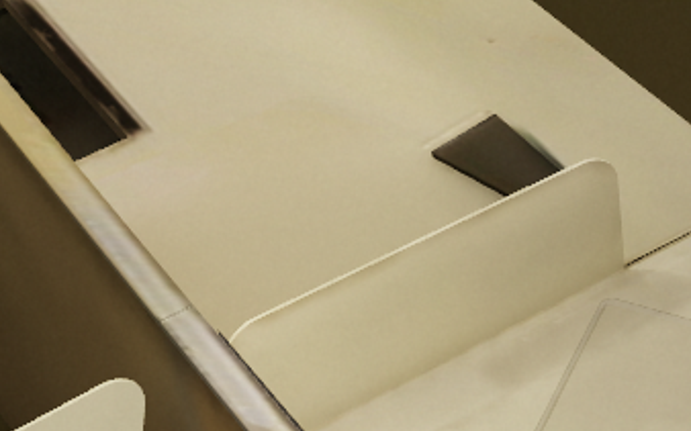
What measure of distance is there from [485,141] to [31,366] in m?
0.848

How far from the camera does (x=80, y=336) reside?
9.948 feet

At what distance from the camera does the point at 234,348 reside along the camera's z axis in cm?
249.3

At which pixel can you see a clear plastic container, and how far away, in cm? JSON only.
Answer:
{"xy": [657, 397], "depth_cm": 268.3}

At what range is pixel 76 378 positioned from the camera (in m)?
3.200

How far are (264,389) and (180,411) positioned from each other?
9.90 inches

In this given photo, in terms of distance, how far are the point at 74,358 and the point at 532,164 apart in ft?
2.248

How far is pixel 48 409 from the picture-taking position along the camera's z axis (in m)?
3.542

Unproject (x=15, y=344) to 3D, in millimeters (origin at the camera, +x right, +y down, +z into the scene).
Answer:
(-513, 200, 3551)

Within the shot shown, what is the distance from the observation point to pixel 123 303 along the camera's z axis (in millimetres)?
2698

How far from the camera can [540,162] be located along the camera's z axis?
3.057 metres

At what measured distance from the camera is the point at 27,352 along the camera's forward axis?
3479 millimetres

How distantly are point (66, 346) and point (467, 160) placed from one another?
61.3cm

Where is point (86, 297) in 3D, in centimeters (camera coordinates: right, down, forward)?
(-32.6, 10.3, 288.1)

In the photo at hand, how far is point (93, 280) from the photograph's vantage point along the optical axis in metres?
2.802
